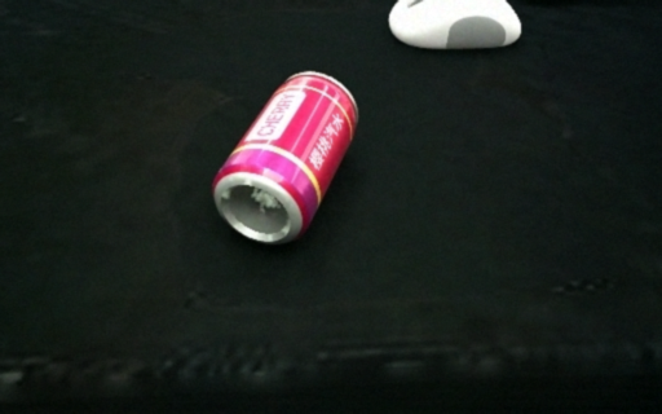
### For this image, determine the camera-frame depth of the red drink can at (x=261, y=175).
Close to 29.0 centimeters.

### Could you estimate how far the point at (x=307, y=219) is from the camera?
Somewhere near 30.2 centimeters.

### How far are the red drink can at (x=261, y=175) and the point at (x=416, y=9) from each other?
They're about 24.0 centimeters apart.

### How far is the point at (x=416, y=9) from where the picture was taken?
Roughly 46.7 centimeters from the viewpoint.

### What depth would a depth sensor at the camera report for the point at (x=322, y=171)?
Roughly 31.3 centimeters.

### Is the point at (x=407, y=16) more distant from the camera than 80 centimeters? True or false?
false

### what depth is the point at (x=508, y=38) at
Somewhere near 47.1 centimeters.

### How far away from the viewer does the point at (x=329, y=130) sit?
32.5 centimeters or so.

